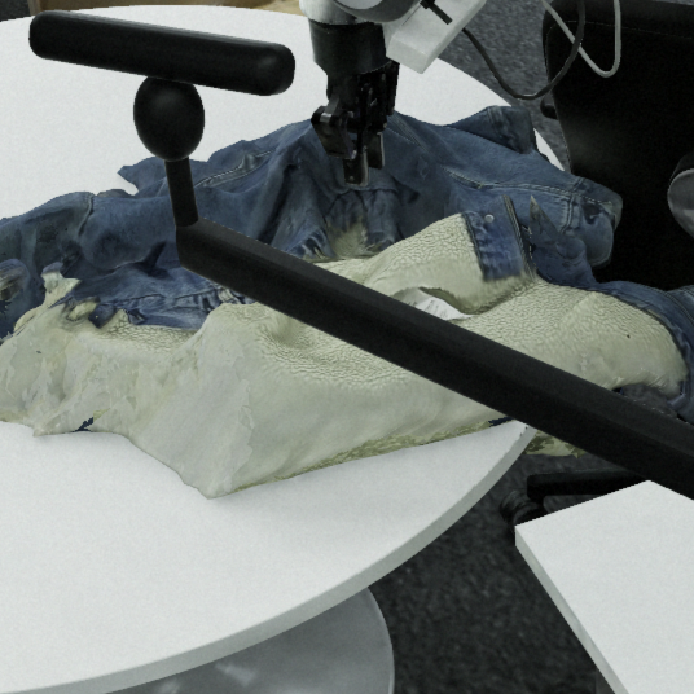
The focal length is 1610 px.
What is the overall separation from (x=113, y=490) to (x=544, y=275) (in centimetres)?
46.4

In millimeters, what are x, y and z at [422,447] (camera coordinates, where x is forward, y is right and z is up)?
(1500, 69, -92)

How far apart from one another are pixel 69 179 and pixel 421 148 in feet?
1.50

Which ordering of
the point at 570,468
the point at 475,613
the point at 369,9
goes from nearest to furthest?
the point at 369,9 < the point at 475,613 < the point at 570,468

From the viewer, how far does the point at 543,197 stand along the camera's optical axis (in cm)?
166.0

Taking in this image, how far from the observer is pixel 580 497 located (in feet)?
8.07

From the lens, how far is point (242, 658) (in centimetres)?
222.1

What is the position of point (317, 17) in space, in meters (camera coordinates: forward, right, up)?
(1.359, -0.024, 0.280)

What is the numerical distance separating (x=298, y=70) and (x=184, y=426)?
2.356ft

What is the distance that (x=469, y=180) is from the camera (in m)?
1.71

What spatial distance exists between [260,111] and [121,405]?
0.58 metres

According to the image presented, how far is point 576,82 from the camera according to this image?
169.6 cm

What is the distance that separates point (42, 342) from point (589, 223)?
562mm

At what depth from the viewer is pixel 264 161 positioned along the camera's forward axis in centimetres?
170.4

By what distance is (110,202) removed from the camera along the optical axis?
1.64 m

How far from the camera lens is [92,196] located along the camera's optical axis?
5.408 ft

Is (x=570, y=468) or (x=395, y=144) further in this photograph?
(x=570, y=468)

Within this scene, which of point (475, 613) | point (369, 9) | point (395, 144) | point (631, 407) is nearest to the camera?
point (631, 407)

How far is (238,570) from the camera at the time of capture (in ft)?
4.59

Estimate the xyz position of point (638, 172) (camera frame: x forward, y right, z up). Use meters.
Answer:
(1.757, 0.316, 0.189)

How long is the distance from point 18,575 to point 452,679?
94.2 centimetres

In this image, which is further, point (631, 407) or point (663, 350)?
point (663, 350)
